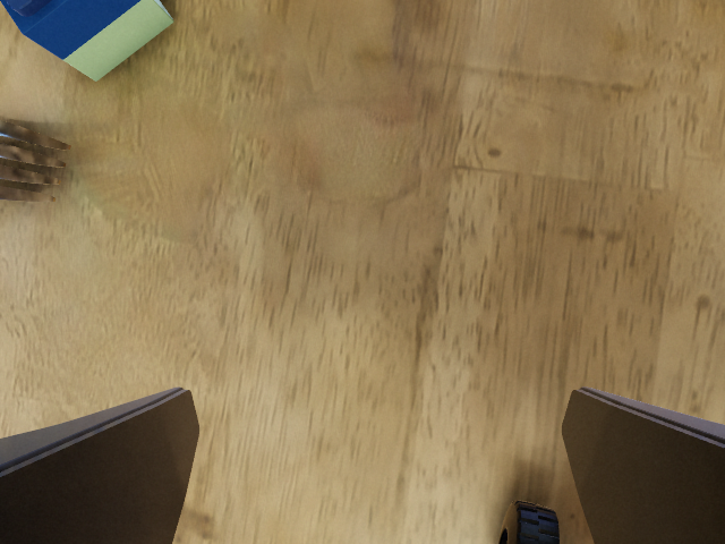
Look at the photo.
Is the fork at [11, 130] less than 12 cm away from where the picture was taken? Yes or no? no
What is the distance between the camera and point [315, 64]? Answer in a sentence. The distance between the lens and point [315, 64] is 21.4 cm.
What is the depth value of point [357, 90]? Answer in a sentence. The distance from the camera to point [357, 90] is 21.2 cm.
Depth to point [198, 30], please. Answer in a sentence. The camera is separated from point [198, 30] by 22.0 cm.
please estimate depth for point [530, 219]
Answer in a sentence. The z-distance from the camera to point [530, 219] is 20.3 cm.
